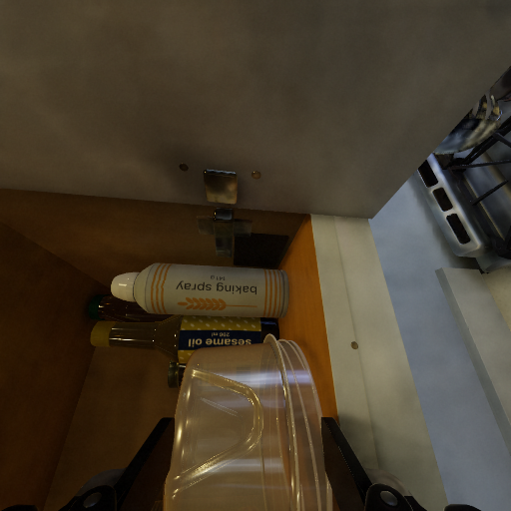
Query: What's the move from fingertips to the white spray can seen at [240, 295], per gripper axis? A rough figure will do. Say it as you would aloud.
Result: One centimetre to the left, six centimetres up, ten centimetres forward
